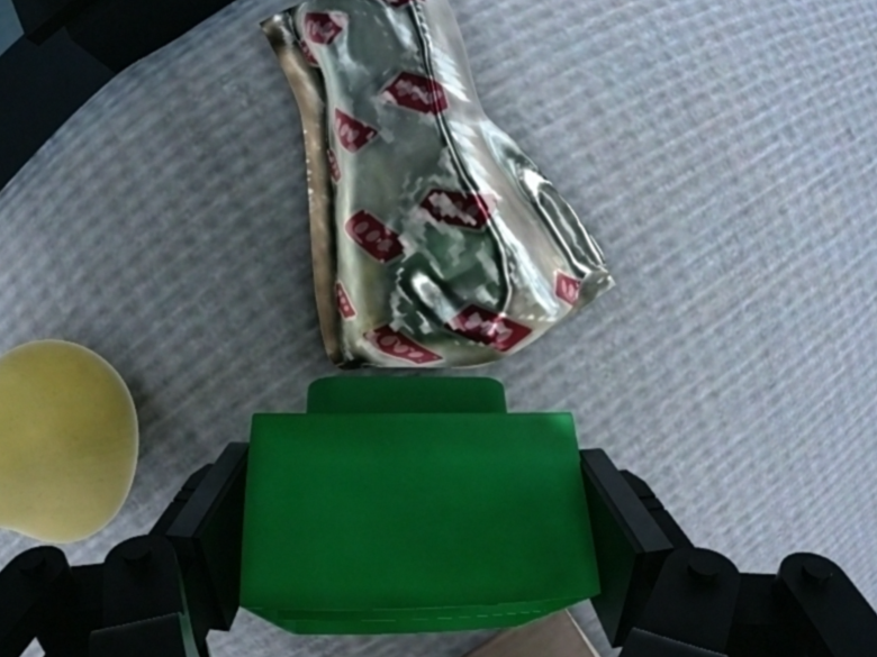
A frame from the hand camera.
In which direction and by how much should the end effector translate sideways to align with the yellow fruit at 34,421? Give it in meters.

Left: 0.118m

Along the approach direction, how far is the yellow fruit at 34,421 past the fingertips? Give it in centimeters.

About 1.9cm

